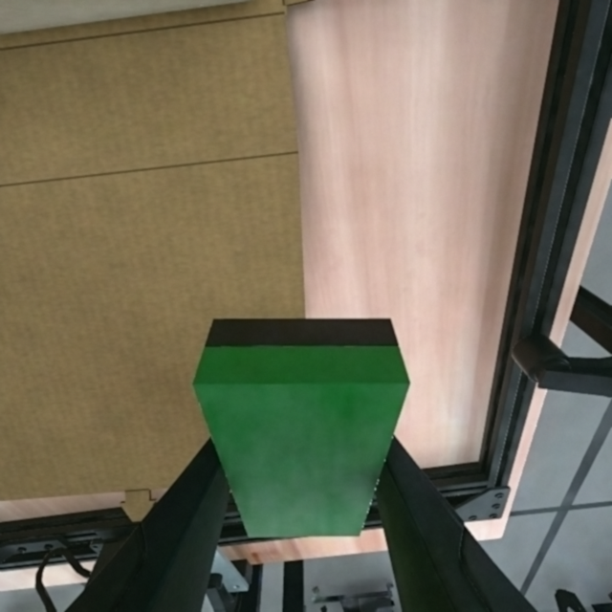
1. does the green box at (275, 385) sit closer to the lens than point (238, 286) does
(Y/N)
Y
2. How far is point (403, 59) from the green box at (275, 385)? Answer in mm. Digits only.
156
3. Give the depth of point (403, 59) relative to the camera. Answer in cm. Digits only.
14.3
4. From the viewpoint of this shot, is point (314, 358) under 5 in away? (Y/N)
Y
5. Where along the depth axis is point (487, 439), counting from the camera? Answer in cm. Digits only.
28.3
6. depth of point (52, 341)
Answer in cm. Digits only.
16.5
